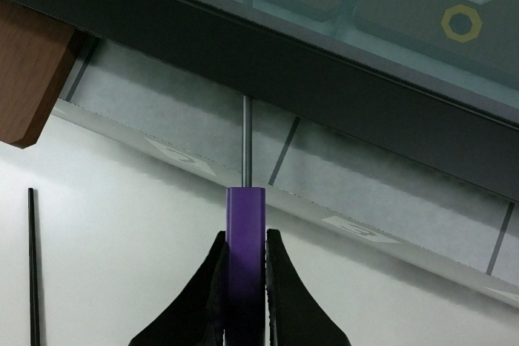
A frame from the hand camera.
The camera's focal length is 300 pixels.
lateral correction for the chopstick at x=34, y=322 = left
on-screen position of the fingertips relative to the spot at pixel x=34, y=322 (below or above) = above
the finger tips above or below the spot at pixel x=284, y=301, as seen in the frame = above
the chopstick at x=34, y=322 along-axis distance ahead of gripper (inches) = 1.6
